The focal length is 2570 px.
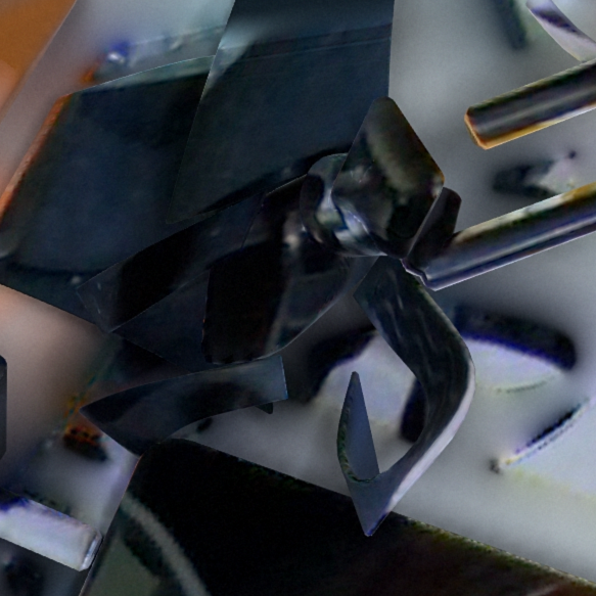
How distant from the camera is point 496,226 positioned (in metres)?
0.585

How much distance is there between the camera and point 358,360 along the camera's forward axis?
2.072 feet

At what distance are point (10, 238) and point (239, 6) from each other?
0.088 metres

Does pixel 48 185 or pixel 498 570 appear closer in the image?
pixel 498 570

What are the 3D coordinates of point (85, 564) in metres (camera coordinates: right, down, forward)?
(-0.047, 0.058, 0.564)

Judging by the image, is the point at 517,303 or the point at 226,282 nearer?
the point at 226,282

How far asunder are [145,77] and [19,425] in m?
0.099

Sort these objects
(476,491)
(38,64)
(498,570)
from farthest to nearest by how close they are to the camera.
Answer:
(38,64)
(476,491)
(498,570)

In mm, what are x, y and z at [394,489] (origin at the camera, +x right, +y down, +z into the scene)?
(21, 41, 550)

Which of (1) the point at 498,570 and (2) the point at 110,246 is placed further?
(2) the point at 110,246

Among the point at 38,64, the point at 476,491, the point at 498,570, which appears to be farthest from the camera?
the point at 38,64

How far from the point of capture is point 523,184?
0.663 m

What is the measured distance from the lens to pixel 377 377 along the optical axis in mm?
630

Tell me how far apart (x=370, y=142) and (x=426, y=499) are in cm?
9.1

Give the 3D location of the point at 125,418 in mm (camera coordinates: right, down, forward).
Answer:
(-39, 27, 587)

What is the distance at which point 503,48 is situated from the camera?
0.682 m

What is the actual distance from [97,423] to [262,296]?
51 mm

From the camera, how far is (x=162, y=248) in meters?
0.588

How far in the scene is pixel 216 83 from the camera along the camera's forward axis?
0.638m

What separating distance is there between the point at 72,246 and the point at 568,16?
15.6 cm

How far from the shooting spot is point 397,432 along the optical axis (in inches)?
24.55

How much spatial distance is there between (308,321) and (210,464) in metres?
0.039

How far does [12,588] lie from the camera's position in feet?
1.938
